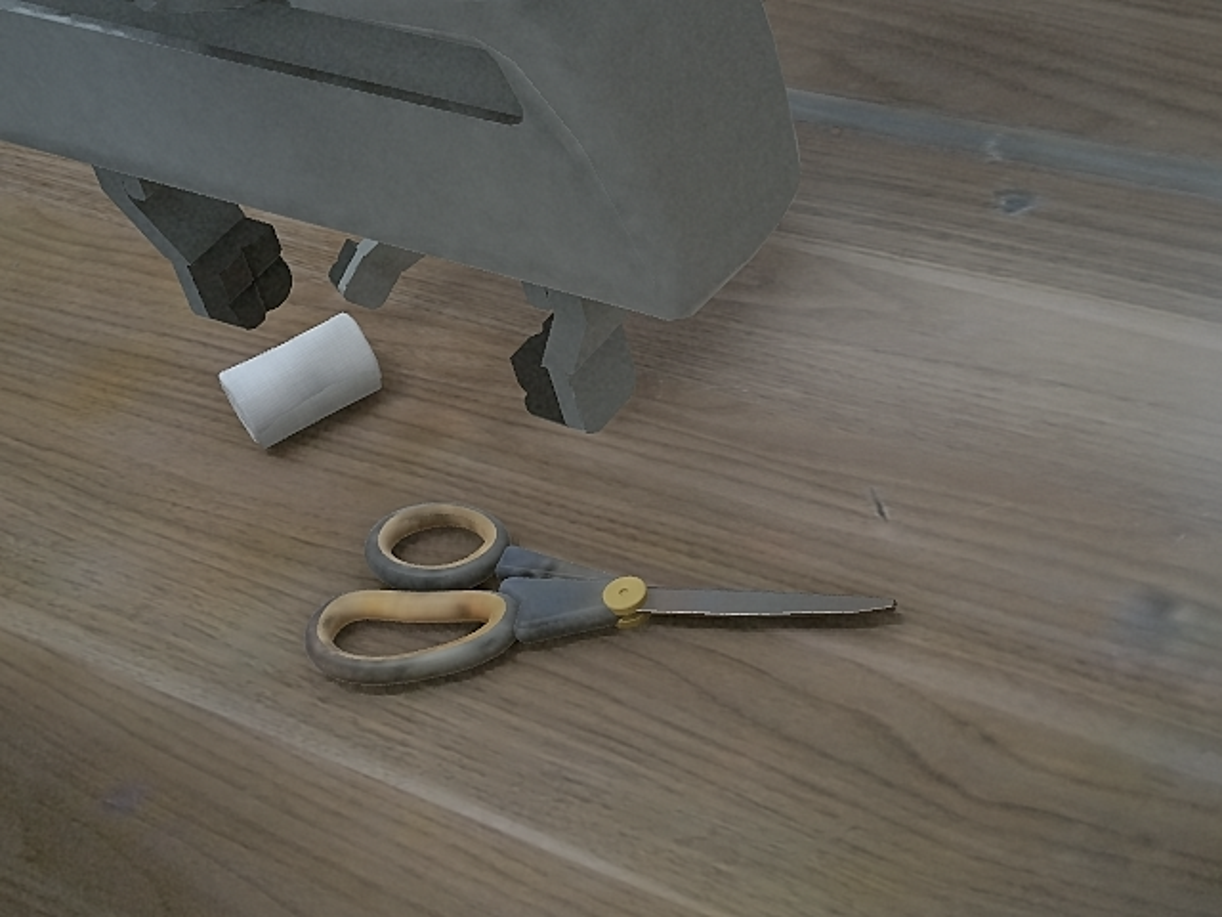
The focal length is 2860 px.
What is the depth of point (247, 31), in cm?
51.8
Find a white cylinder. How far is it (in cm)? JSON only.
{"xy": [335, 381], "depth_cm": 105.9}
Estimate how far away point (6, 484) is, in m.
1.089
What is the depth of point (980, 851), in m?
0.839
